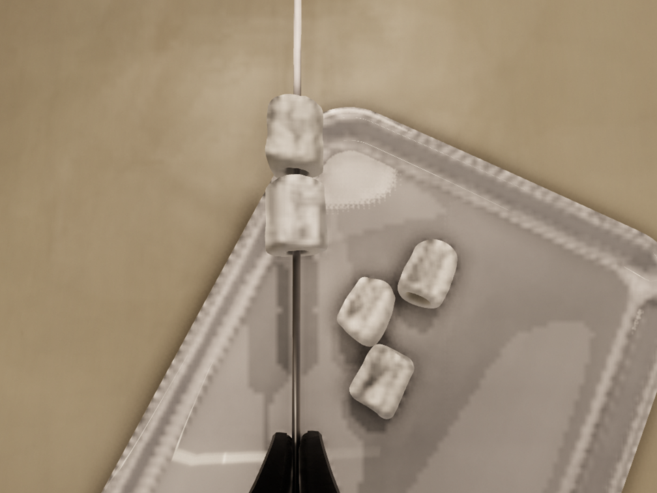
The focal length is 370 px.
I need to know whether the white hollow cylinder seen at (296, 197) is less than 100 millimeters from the hand's fingertips. yes
